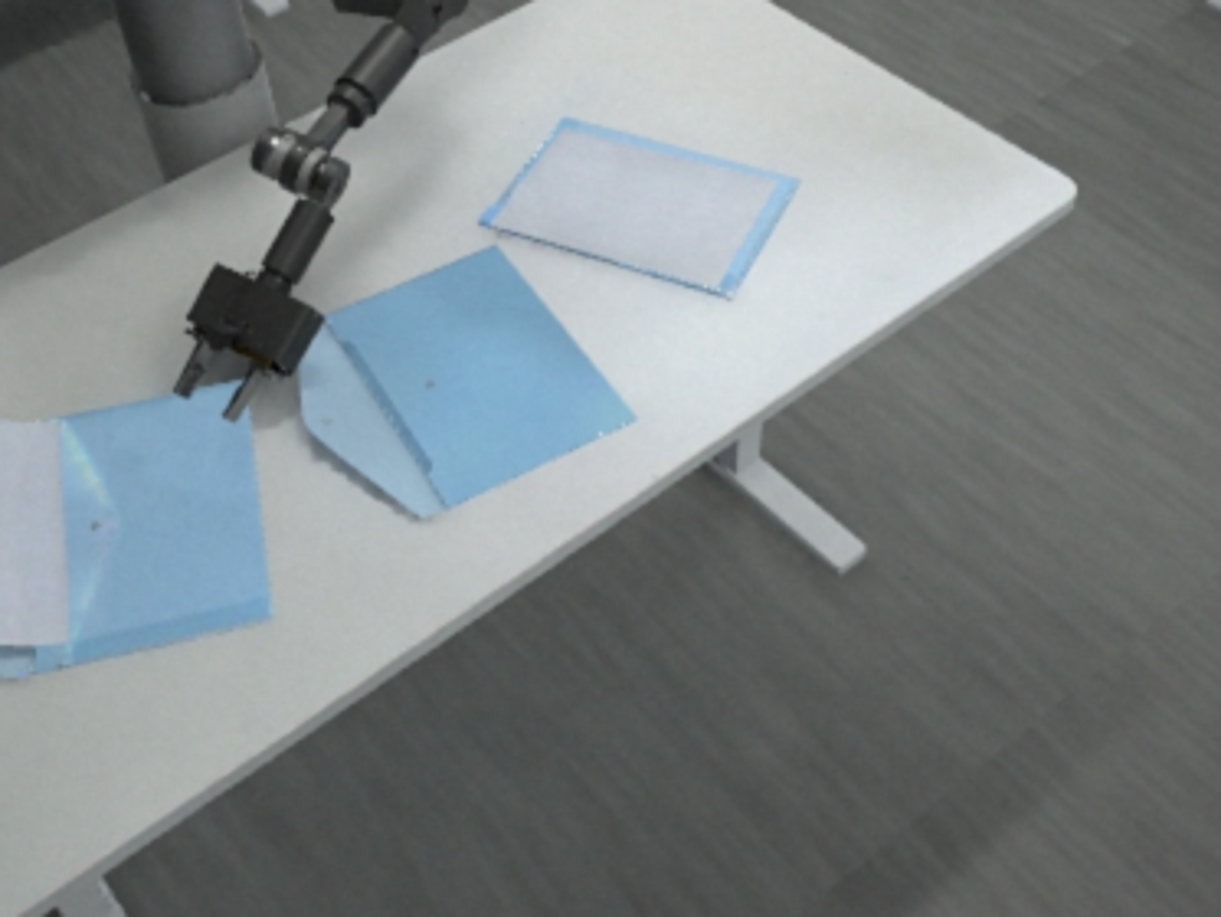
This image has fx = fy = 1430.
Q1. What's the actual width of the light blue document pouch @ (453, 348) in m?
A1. 0.31 m

